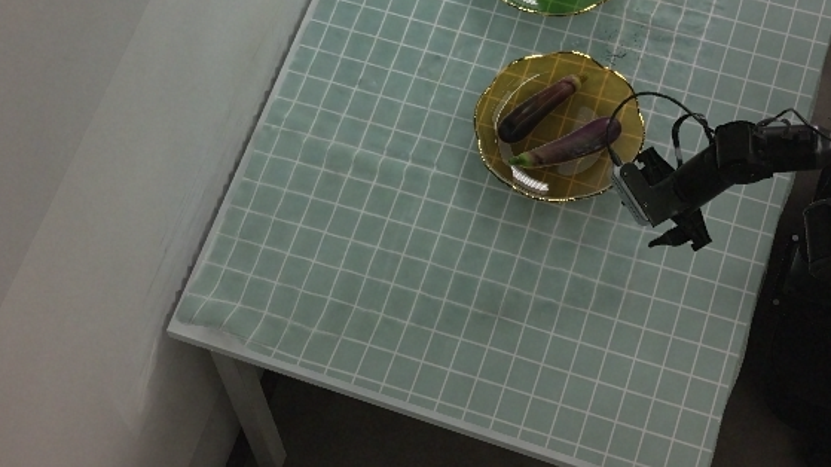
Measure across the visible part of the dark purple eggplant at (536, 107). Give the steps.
Physical size ≈ 15.1 cm
Endpoints: (501, 140), (573, 74)
Apparent size = √((573 - 501)² + (140 - 74)²) = 98 px
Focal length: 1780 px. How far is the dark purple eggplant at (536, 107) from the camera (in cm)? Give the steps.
Distance = focal length × physical size / apparent size = 1780 × 15.1 / 98 = 274.3 cm
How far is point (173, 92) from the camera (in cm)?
231.5
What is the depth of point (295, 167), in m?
2.64
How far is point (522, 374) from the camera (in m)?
2.47
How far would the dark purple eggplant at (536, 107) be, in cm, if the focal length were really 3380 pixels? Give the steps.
Distance = focal length × physical size / apparent size = 3380 × 15.1 / 98 = 520.8 cm
